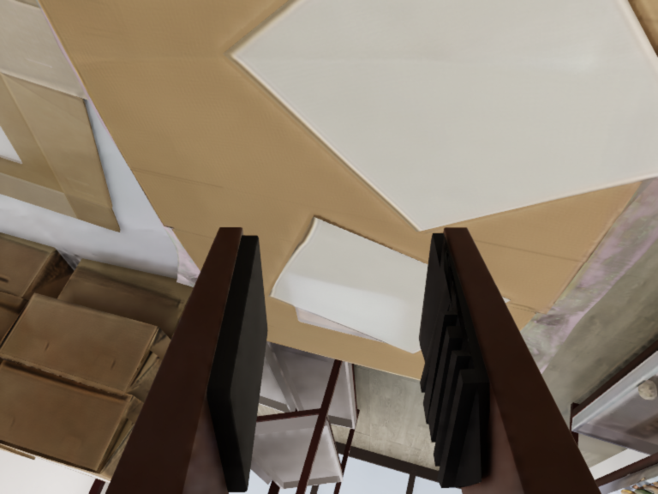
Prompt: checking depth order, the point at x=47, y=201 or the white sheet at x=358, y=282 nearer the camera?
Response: The white sheet at x=358, y=282

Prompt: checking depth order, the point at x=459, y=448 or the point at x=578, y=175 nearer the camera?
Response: The point at x=459, y=448

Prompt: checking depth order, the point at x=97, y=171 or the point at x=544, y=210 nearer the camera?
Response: The point at x=544, y=210

